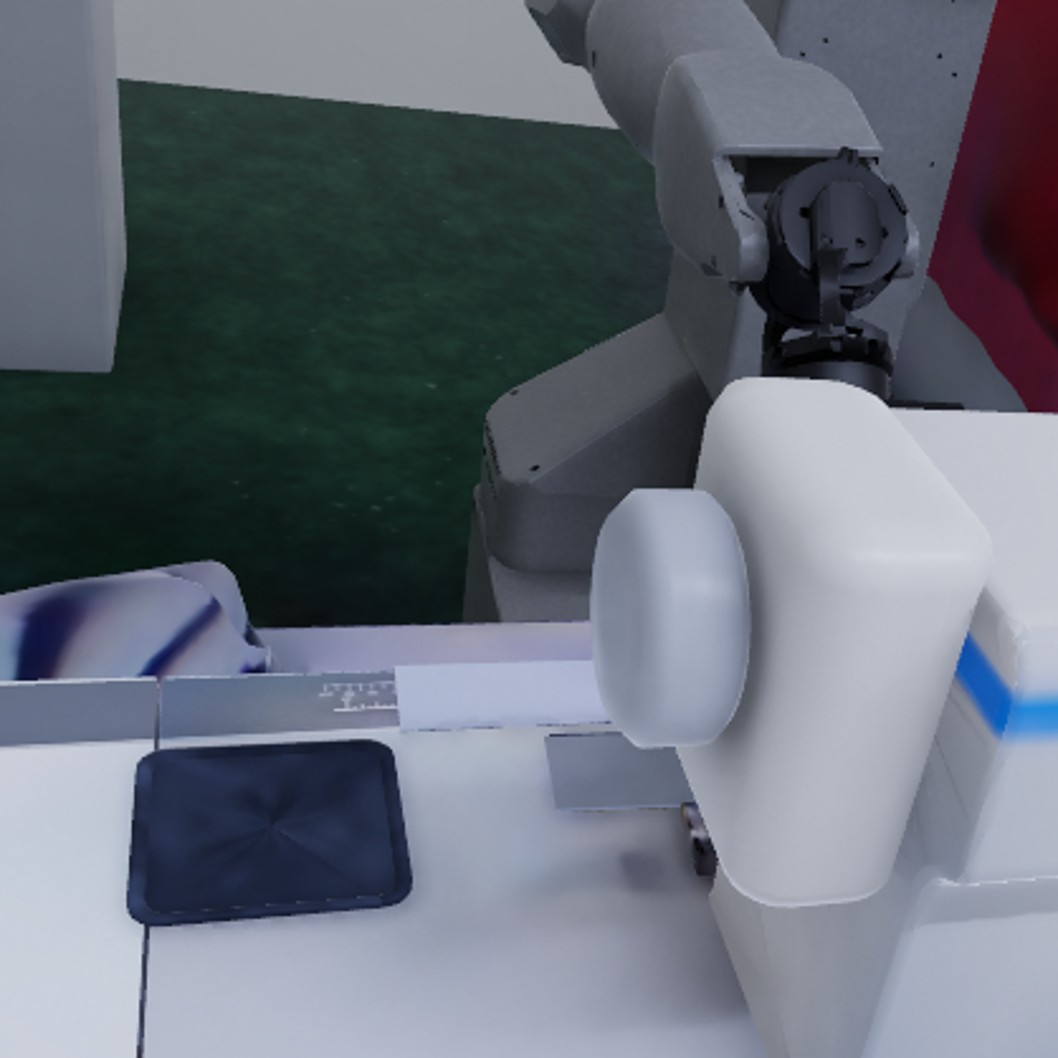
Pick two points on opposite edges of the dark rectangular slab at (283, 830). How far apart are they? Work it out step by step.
True span ≈ 10.0 cm
Edges: (131, 838), (404, 825)
Apparent span = √((404 - 131)² + (838 - 825)²) = 273 px
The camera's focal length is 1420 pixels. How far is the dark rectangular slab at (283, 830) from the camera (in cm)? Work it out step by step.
Distance = focal length · true span / apparent span = 1420 · 10.0 / 273 = 52.0 cm
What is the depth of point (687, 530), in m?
0.37
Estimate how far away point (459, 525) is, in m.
2.11
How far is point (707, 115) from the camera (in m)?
0.70
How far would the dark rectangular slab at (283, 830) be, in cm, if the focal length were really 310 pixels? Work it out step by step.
Distance = focal length · true span / apparent span = 310 · 10.0 / 273 = 11.4 cm
